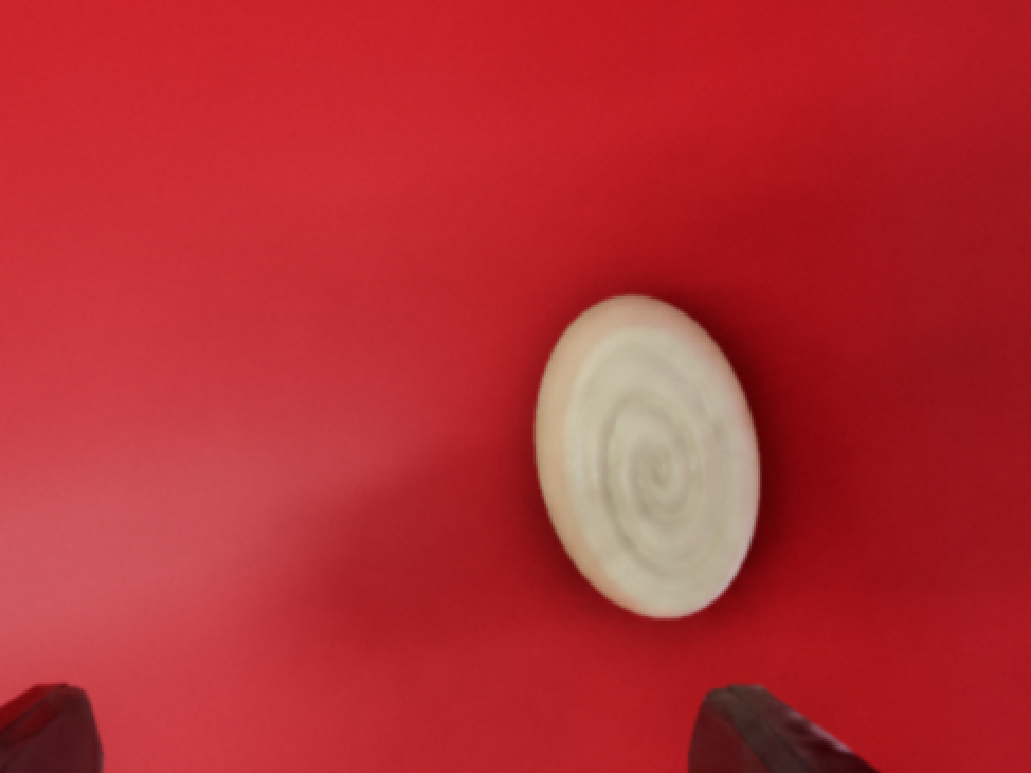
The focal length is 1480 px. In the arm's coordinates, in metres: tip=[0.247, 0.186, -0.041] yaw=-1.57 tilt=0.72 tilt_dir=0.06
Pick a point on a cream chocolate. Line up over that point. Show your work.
Cream chocolate: pixel (629, 405)
Going straight down, the gripper lands at: (416, 573)
Offset right in the image ≈ 0.025 m
Offset up in the image ≈ 0.022 m
Image right, in the arm's axes = (cos(yaw), sin(yaw)) = (cos(-1.57), sin(-1.57)) = (0.001, -1.000)
Image up, in the arm's axes = (-sin(yaw), cos(yaw)) = (1.000, 0.001)
Move = offset right · image right + offset up · image up = 0.025 · (0.001, -1.000) + 0.022 · (1.000, 0.001) = (0.022, -0.025) m
New position = tip + move = (0.247, 0.186) + (0.022, -0.025) = (0.269, 0.161) m
Length of the move = √(0.022² + (-0.025)²) = 0.033 m
Lined up before moving (within 0.02 m)? 0.033 ≥ 0.02, so no
